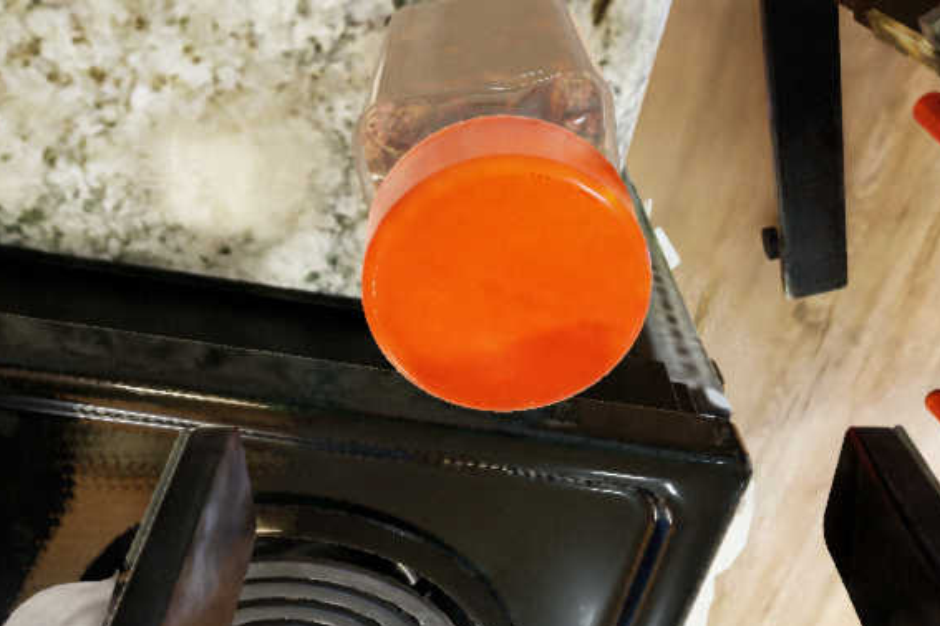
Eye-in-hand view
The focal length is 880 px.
1. What direction, left or right, puts the gripper in line with the spot at pixel <226, 98>?
left
2. What is the remaining forward travel for the fingers to reach the spot at pixel <226, 98>? Report lengths in centimetres. Just the number.
18.2
3. Given the gripper's current pointing direction, how far ahead of the fingertips is the spot at pixel <38, 492>? Report lengths in centimetres. Just the number.
12.8
